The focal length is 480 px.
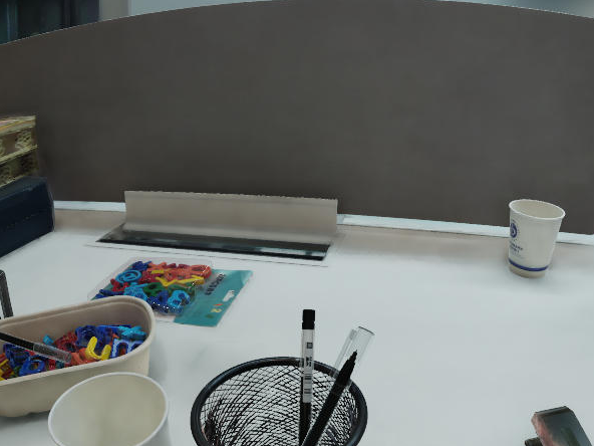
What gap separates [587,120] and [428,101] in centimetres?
22.9

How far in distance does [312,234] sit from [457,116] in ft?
0.88

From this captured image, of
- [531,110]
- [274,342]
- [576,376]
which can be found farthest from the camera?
[531,110]

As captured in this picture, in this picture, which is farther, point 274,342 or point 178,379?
point 274,342

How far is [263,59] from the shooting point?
0.68m

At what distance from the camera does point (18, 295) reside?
560 mm

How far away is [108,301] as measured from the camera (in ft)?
1.45

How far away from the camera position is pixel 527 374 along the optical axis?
14.91 inches

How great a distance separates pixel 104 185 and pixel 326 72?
1.475 feet

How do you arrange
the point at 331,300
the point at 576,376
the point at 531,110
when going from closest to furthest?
the point at 576,376, the point at 331,300, the point at 531,110

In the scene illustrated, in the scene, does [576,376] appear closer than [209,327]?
Yes

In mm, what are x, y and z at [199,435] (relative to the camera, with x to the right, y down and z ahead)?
(-48, 99, 210)

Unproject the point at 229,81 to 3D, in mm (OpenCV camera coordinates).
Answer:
(-105, -212, 707)

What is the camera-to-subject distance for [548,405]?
0.34m

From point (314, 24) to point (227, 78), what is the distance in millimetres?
155

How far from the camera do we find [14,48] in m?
0.79

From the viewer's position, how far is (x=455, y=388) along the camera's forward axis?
372 millimetres

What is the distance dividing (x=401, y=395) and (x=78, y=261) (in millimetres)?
500

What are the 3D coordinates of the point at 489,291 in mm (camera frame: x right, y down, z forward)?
(223, 79, 525)

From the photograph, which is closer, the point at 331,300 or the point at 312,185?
the point at 331,300

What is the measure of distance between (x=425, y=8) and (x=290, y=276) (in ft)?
1.30

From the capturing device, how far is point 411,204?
0.70m

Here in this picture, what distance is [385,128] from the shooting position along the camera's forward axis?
0.67 m
